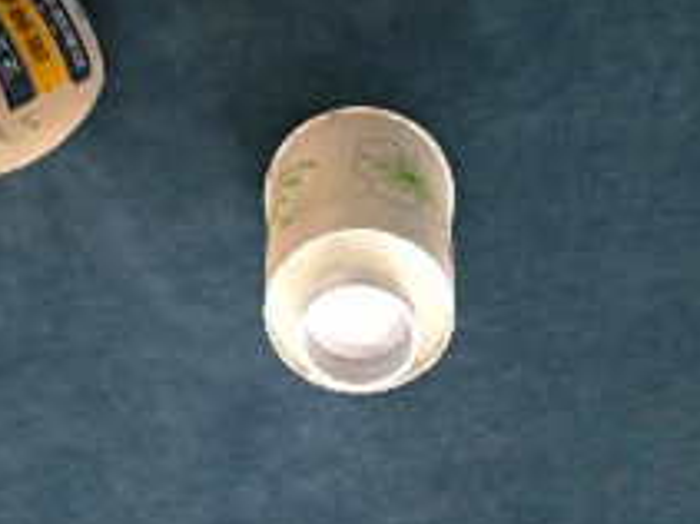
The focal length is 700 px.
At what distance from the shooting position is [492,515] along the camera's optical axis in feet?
1.150

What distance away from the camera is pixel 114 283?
0.956 ft

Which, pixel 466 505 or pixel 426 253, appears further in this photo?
pixel 466 505

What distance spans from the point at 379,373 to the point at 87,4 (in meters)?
0.161

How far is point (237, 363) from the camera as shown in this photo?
0.309 m

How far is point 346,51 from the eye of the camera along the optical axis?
0.806ft

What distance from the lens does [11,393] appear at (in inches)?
12.53

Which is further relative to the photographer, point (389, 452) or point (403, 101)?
point (389, 452)

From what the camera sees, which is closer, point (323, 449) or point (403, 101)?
point (403, 101)

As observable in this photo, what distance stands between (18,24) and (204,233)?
108 mm

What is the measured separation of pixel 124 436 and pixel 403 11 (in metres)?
0.225

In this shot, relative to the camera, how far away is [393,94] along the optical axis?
253mm

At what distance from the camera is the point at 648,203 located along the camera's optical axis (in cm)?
27.2

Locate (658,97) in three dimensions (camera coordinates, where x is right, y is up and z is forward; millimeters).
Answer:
(113, 61, 252)

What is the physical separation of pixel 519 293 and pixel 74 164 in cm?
18.4

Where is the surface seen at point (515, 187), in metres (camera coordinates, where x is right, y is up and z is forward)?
(0.064, 0.030, 0.269)

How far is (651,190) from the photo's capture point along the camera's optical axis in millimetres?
269
